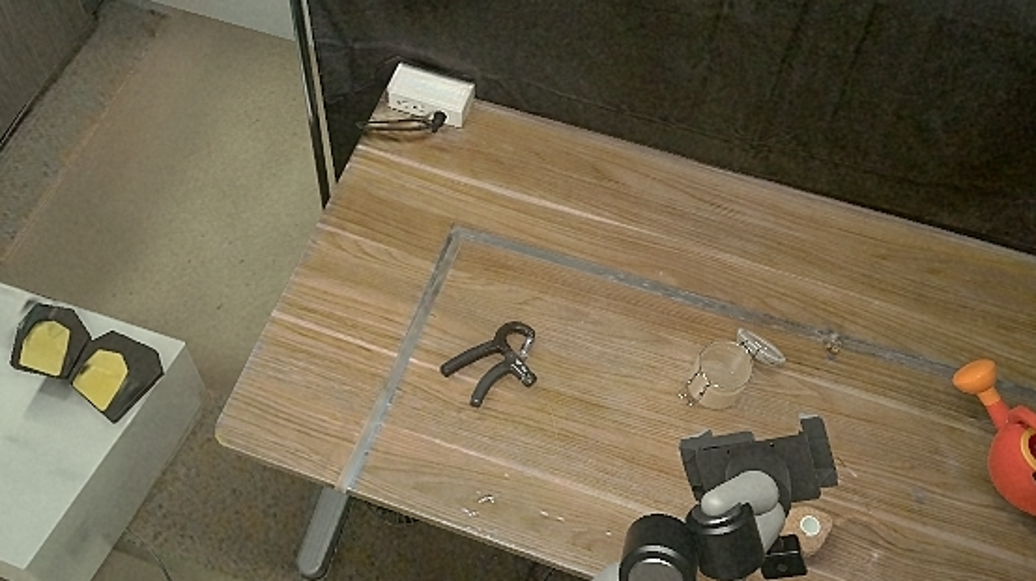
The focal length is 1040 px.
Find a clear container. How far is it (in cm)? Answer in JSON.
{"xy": [722, 382], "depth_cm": 156.7}
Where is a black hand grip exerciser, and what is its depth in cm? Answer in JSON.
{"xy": [479, 391], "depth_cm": 153.4}
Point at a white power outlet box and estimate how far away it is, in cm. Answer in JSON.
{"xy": [408, 83], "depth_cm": 180.6}
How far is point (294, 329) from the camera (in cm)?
160.7
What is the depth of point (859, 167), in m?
1.687
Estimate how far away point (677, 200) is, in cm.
174.3
